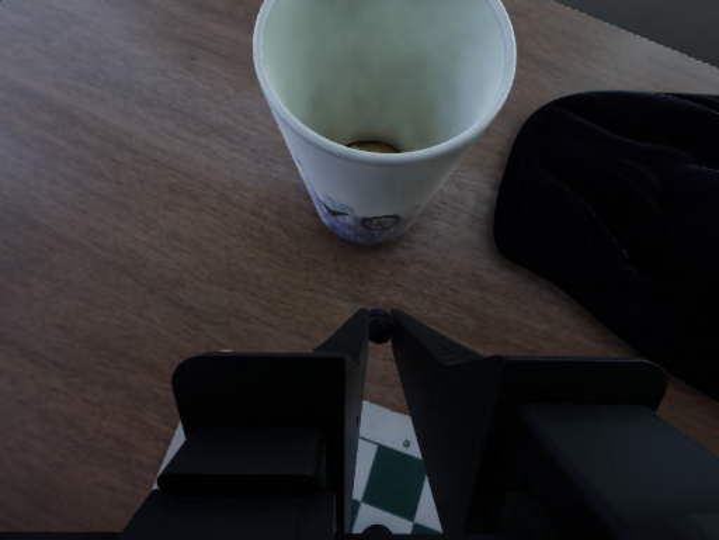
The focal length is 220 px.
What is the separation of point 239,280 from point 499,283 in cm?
21.3

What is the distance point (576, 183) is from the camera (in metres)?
0.159

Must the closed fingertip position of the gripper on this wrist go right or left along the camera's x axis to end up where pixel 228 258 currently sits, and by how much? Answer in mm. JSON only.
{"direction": "left", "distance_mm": 116}

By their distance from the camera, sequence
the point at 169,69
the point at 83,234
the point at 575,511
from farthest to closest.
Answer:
the point at 169,69
the point at 83,234
the point at 575,511

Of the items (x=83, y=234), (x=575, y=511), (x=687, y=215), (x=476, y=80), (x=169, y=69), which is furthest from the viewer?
(x=169, y=69)

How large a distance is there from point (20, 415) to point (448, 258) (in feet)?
1.127

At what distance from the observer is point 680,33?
91.7cm

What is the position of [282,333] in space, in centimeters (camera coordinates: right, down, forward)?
(-6.0, 5.0, 16.9)

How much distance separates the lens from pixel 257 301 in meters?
0.172

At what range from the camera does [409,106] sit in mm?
145

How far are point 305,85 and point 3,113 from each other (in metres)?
0.299

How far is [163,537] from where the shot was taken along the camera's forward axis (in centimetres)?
2.9

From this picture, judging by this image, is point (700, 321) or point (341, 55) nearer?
point (341, 55)

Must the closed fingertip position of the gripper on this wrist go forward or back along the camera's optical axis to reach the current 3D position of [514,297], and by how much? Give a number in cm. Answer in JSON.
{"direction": "forward", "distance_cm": 6.6}

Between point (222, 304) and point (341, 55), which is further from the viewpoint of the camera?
point (222, 304)

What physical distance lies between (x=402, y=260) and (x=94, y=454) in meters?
0.267

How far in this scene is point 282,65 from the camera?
9.6 centimetres

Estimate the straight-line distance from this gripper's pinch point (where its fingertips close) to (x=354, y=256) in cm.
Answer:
7.9

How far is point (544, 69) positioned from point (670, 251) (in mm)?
195

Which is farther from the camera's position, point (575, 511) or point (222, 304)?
point (222, 304)

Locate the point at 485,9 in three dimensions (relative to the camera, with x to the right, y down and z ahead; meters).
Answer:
(0.050, -0.103, 0.085)

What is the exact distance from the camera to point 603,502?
0.025 m

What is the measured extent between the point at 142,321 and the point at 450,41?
0.268 metres

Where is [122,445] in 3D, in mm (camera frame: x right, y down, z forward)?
(-171, 127, 156)

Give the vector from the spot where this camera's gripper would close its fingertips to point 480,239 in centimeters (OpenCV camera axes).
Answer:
(9.5, -5.1, 7.3)

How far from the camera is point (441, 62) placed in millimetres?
112

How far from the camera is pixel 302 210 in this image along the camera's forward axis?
184mm
